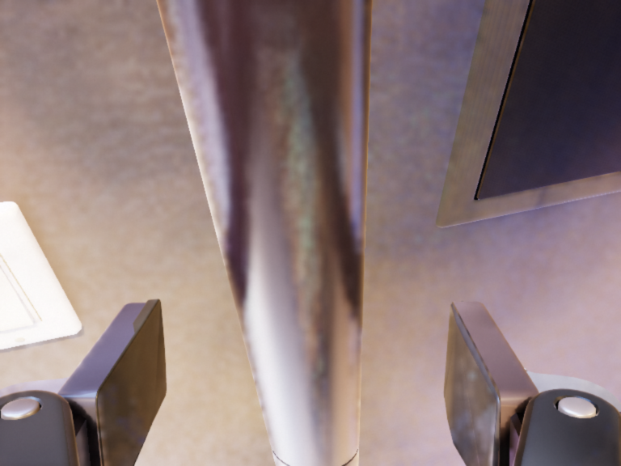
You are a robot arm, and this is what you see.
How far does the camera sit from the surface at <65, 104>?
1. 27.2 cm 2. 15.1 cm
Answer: 1.
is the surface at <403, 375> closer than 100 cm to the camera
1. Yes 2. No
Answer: 1.
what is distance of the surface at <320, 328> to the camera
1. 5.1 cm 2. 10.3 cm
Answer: 2.
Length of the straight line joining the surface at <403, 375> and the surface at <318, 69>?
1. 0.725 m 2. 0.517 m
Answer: 2.
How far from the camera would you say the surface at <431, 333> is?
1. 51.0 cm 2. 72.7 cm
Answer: 1.
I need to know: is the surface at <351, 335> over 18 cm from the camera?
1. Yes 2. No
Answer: 2.
